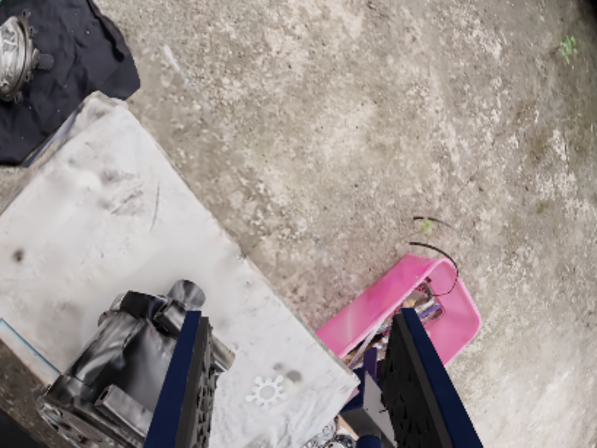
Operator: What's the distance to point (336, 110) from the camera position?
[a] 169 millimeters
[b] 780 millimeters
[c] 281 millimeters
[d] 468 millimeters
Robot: [b] 780 millimeters
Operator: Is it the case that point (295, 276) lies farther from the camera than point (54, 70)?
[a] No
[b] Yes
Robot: [b] Yes
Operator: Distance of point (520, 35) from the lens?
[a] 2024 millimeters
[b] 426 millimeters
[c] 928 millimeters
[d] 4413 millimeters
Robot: [c] 928 millimeters
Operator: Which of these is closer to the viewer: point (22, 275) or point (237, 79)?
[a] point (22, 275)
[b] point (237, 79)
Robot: [a] point (22, 275)
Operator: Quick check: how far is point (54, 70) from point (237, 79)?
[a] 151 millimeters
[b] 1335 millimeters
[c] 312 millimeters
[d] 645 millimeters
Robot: [c] 312 millimeters
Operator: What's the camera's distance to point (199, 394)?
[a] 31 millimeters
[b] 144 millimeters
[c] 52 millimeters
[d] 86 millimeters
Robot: [d] 86 millimeters
